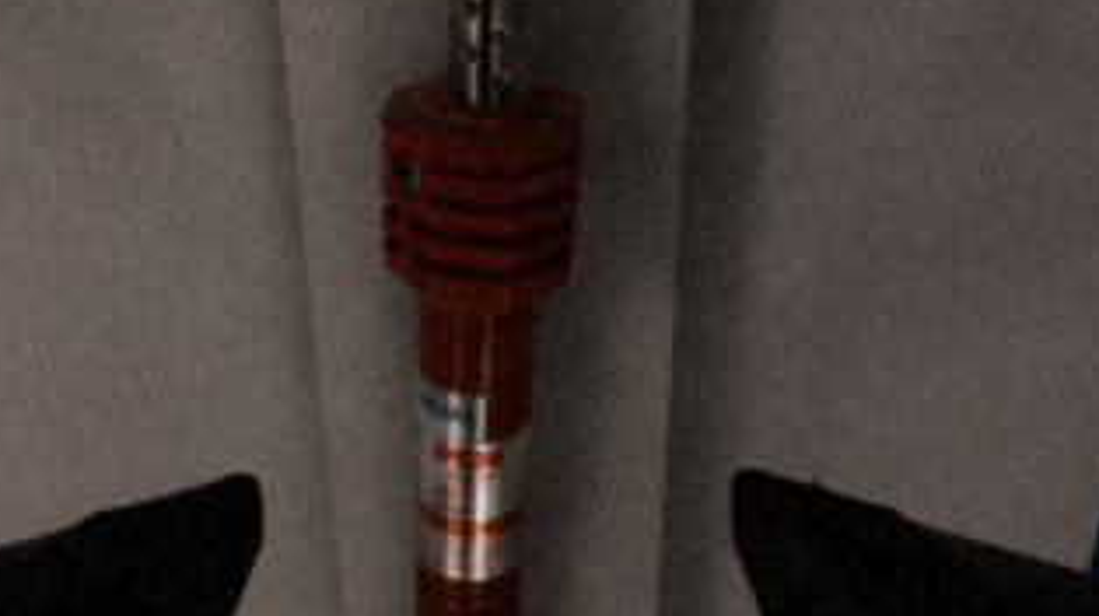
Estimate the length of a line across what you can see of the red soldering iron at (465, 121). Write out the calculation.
Real size ≈ 2.5 cm
Opposite edges: (381, 114), (583, 133)
Size in pixels = √((583 − 381)² + (133 − 114)²) = 203 px
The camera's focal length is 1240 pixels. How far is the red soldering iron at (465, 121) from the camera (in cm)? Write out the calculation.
Depth = focal length × real size ÷ size in pixels = 1240 × 2.5 ÷ 203 = 15.3 cm
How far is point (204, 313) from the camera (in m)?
0.203
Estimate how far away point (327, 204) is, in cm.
17.6
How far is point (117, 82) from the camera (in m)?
0.183
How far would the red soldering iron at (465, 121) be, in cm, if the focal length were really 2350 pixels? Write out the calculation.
Depth = focal length × real size ÷ size in pixels = 2350 × 2.5 ÷ 203 = 28.9 cm
